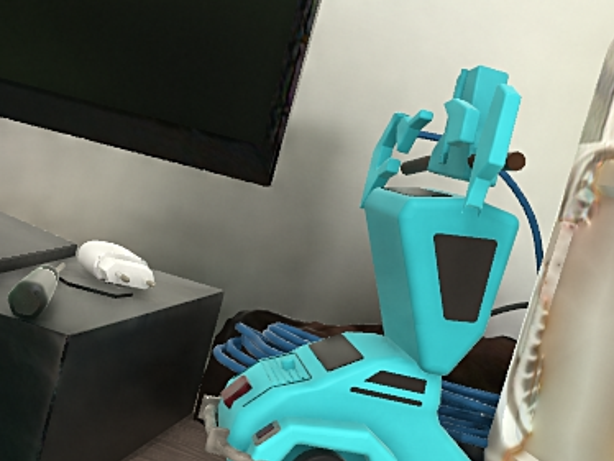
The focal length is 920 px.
the green screwdriver near x=25, y=296 camera distance - 445 millimeters
range to the teal toy car near x=378, y=414 - 407 millimeters
the spot at x=481, y=95 distance from lens - 428 millimeters
the spot at x=86, y=17 distance from lens - 556 millimeters
